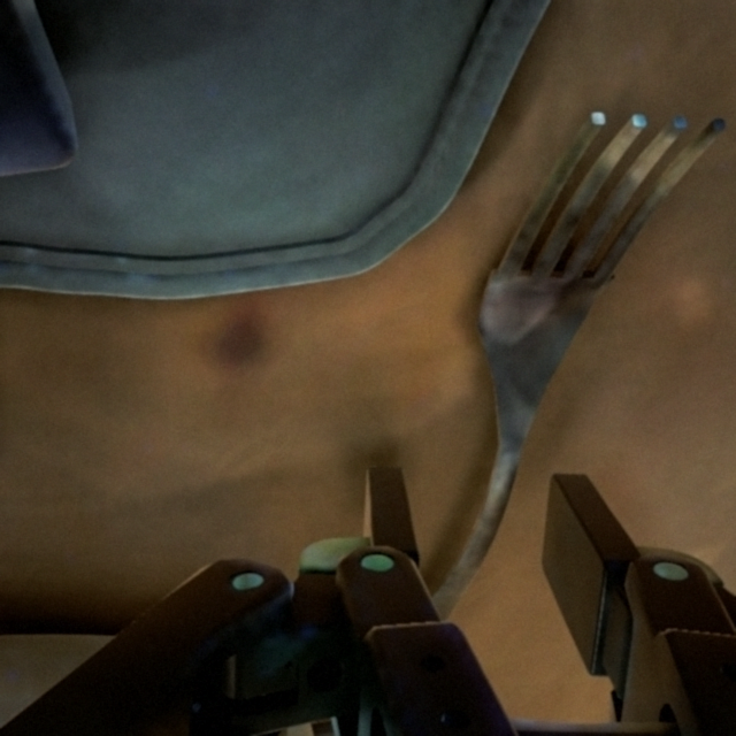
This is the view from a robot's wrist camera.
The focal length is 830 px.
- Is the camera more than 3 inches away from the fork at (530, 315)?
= Yes
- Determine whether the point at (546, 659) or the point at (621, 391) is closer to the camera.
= point at (621, 391)
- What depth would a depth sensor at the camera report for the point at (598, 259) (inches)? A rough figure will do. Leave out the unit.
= 6
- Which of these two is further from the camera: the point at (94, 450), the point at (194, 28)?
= point at (94, 450)
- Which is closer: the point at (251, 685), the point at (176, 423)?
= point at (251, 685)
